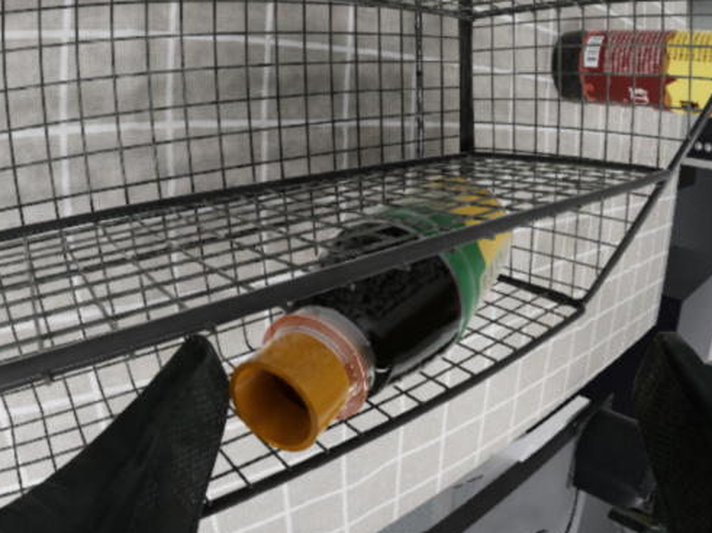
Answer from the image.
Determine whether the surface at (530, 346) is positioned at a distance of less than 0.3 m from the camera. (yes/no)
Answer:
Yes.
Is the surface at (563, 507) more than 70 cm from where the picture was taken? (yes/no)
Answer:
No.
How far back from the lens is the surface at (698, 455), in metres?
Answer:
0.080 m.
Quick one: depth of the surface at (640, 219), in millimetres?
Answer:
193 mm.
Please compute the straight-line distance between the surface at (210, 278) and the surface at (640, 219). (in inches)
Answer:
7.7 in.
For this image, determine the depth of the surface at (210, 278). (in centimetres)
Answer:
24.2 cm.
